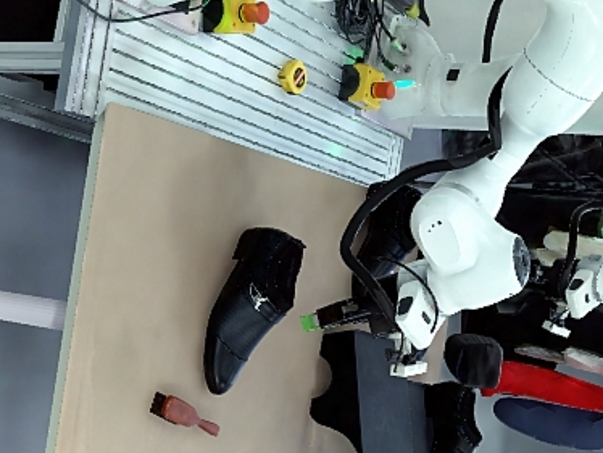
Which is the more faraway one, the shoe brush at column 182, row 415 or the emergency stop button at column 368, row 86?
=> The emergency stop button.
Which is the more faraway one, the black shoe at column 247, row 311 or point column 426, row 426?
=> Point column 426, row 426.
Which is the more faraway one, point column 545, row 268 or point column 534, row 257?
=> Point column 534, row 257.
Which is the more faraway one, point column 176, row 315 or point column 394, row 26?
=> Point column 394, row 26.
